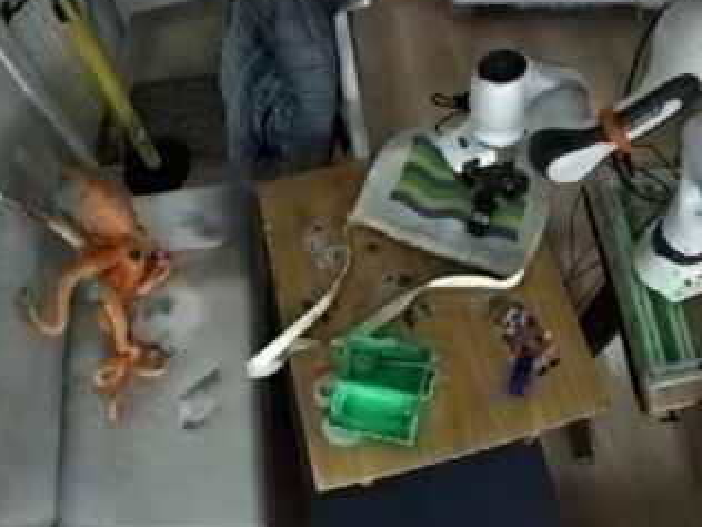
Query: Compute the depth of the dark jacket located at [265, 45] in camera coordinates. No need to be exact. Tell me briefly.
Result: Approximately 107 cm.
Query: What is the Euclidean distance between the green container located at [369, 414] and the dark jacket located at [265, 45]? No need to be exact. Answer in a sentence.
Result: It's about 69 cm.
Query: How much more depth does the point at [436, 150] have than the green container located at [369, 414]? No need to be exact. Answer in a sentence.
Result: Depth difference is 22 cm.
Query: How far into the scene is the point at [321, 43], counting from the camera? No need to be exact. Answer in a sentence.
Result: I'd estimate 108 cm.
